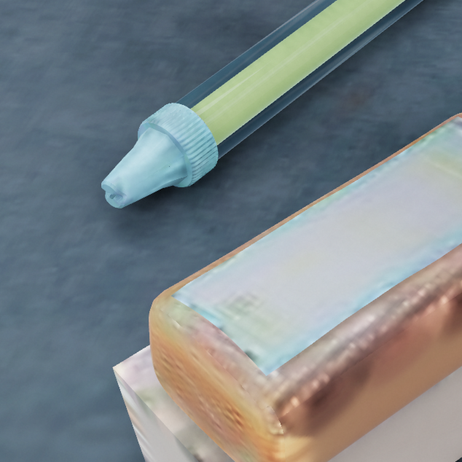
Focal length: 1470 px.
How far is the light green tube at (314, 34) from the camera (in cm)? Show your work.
True size ≈ 2.8 cm
Endpoints: (298, 13), (338, 66)
Size in the image = √((338 - 298)² + (66 - 13)²) = 66 px
Distance = focal length · true size / size in the image = 1470 · 2.8 / 66 = 62.4 cm
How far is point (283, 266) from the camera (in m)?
0.409
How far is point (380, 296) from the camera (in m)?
0.401
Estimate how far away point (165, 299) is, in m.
0.407
